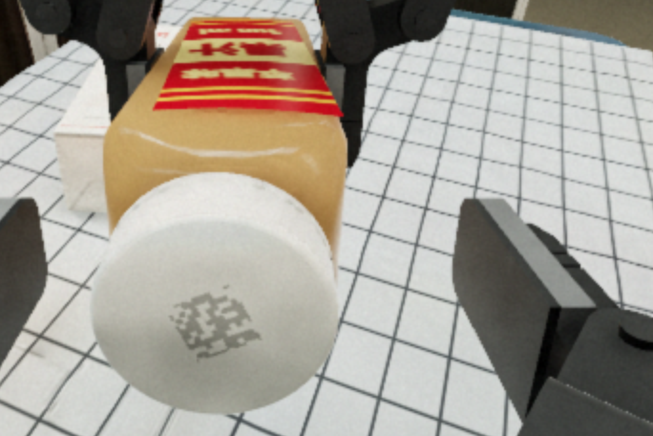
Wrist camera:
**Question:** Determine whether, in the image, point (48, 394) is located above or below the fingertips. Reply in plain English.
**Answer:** In the image, point (48, 394) is below the fingertips.

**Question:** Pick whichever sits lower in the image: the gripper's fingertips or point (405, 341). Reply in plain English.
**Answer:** Point (405, 341) is lower in the image.

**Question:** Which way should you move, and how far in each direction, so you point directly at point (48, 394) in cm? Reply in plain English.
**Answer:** Shift it 13.2 centimetres left and 21.8 centimetres down.

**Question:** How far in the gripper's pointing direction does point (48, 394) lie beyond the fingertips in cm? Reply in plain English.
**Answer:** About 17.0 centimetres.

